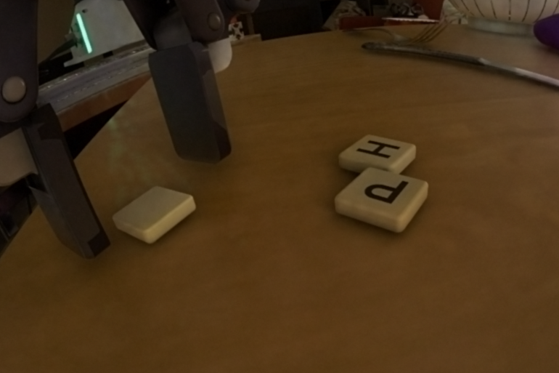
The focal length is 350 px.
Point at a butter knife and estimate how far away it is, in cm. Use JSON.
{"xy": [533, 76], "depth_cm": 16.0}
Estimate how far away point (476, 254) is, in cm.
6.5
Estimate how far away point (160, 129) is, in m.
0.177
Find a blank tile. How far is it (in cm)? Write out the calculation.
Location: (141, 213)
Edge pixels: (127, 233), (181, 192)
Size in pixels = √((181 − 127)² + (233 − 192)²) = 68 px
Physical size ≈ 2.0 cm
Depth = focal length × physical size / size in pixels = 350 × 2.0 / 68 = 10.3 cm
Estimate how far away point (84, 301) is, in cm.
7.6
